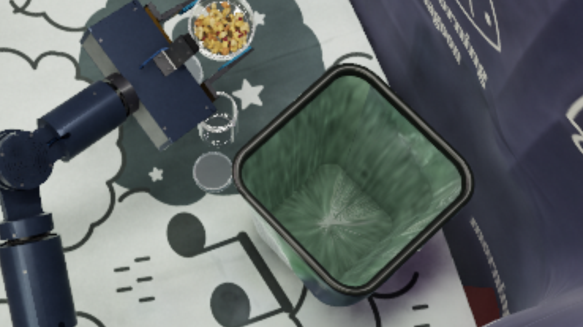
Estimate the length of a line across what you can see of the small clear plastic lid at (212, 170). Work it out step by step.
True size ≈ 6.3 cm
Opposite edges: (212, 152), (212, 192)
Size in the image = 192 − 152 = 40 px
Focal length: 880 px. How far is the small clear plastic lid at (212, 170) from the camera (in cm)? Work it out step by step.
Depth = focal length × true size ÷ size in the image = 880 × 6.3 ÷ 40 = 138.6 cm
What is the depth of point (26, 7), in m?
1.408
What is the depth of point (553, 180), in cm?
94.3
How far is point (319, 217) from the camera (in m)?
1.309
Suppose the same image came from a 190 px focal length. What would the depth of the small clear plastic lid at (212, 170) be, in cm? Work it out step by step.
Depth = focal length × true size ÷ size in the image = 190 × 6.3 ÷ 40 = 29.9 cm
